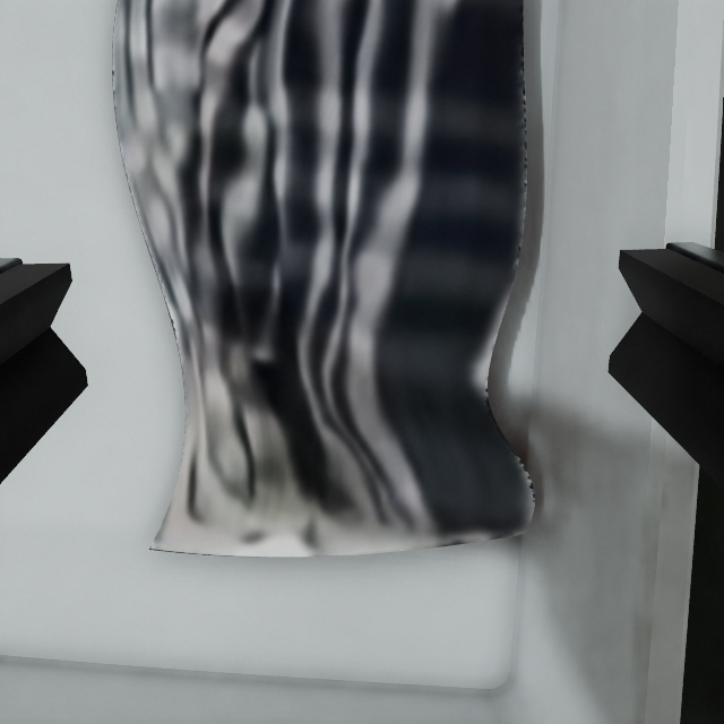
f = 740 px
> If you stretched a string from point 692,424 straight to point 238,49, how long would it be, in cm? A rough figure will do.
My estimate is 13 centimeters.
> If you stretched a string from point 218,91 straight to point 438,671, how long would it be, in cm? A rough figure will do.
My estimate is 15 centimeters.
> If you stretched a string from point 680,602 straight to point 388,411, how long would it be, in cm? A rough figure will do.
My estimate is 7 centimeters.
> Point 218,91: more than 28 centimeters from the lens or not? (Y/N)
N
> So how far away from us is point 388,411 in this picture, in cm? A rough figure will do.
Roughly 16 centimeters.
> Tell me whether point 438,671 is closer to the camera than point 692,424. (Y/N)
N
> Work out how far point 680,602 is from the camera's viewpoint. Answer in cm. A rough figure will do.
I'd estimate 13 centimeters.
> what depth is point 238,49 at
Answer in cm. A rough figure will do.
Depth: 17 centimeters.
